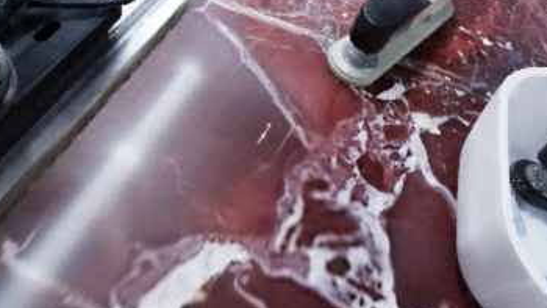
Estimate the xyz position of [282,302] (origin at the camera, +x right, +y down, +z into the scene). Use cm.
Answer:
(0.6, 7.2, 21.7)

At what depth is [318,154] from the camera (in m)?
0.268

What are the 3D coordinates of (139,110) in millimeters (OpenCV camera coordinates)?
(-71, -24, 257)

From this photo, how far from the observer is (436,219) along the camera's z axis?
10.29 inches

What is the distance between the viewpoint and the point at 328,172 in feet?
0.861

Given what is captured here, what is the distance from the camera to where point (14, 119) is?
0.214 metres

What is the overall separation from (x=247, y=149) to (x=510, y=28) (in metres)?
0.297

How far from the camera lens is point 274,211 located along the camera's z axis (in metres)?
0.241

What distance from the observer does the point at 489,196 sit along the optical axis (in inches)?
8.16

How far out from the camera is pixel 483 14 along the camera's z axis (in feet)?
1.294

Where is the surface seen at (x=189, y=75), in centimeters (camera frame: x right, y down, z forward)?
(-4.8, -4.7, 27.8)

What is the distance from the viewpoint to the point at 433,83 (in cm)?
32.7

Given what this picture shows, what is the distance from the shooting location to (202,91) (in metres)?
0.273
